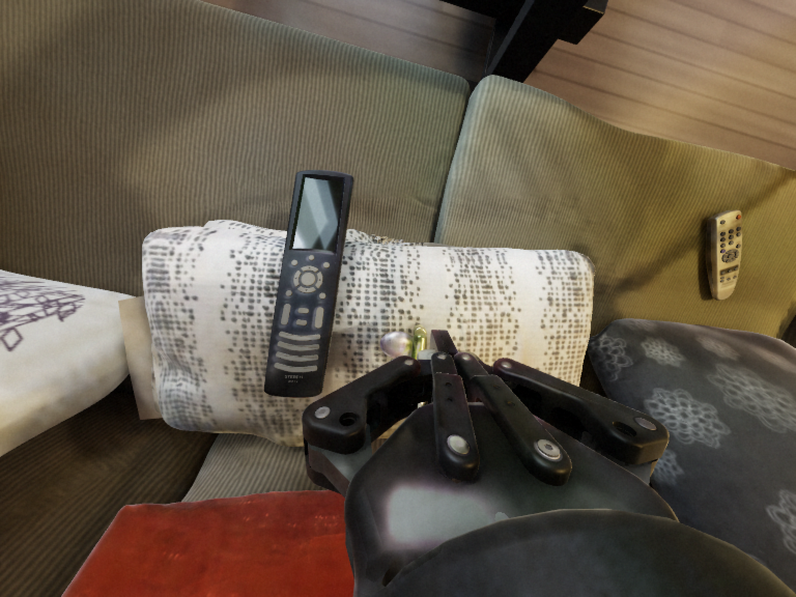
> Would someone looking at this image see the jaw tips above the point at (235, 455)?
Yes.
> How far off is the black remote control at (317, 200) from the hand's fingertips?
Distance is 19.3cm.
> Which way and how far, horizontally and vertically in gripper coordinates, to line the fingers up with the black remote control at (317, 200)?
The gripper should go 11.3cm to the left and 10.8cm up.
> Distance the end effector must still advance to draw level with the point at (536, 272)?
About 13.2cm along the axis.
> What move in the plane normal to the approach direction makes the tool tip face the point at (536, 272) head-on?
Translate 14.4cm to the right and 2.8cm up.
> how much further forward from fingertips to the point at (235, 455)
8.8cm ahead.
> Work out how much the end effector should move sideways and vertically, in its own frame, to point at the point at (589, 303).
Aligning the claw with the point at (589, 303) in the end effector's frame takes 21.6cm to the right and 1.1cm down.
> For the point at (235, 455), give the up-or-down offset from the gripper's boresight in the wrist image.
I'd say 21.1cm down.
